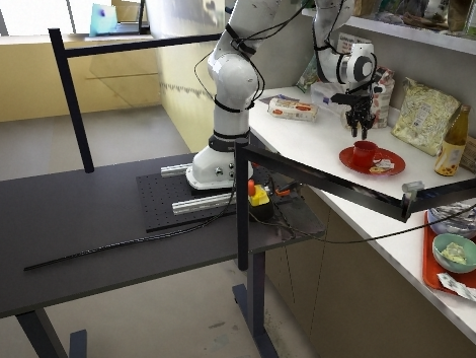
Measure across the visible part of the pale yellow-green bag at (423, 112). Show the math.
True size ≈ 25.7 cm
Endpoints: (409, 144), (434, 88)
Size in pixels = √((434 − 409)² + (144 − 88)²) = 61 px
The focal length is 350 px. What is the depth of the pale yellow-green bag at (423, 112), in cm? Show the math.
Depth = focal length × true size ÷ size in pixels = 350 × 25.7 ÷ 61 = 147.5 cm
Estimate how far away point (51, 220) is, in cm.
102.5
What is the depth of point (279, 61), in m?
2.215
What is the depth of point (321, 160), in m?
1.444
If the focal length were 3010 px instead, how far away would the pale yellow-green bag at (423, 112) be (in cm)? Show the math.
Depth = focal length × true size ÷ size in pixels = 3010 × 25.7 ÷ 61 = 1268.1 cm
